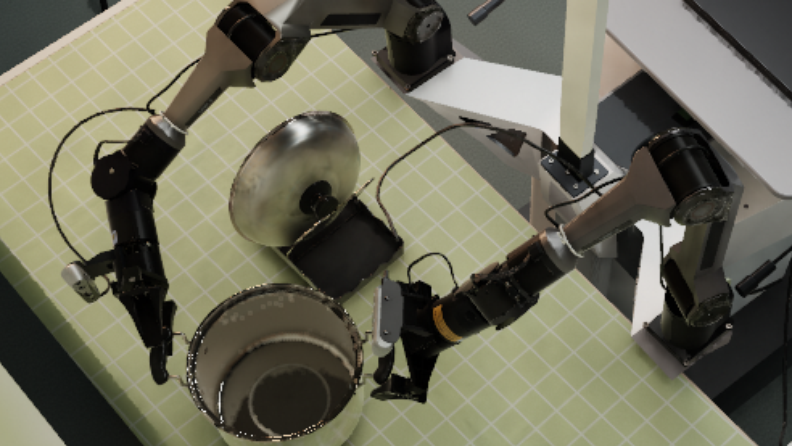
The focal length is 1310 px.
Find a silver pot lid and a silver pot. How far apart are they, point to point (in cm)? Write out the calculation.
Silver pot lid: pixel (303, 156), depth ~ 172.7 cm
Silver pot: pixel (266, 337), depth ~ 181.6 cm
Offset in the image plane ~ 24.4 cm
Depth offset = 181.6 - 172.7 = 8.9 cm
Total distance = sqrt(offset in the image plane**2 + depth offset**2) = sqrt(24.4**2 + 8.9**2) = 26.0 cm
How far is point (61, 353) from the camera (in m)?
2.638
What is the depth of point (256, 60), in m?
1.646
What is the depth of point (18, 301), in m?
2.685
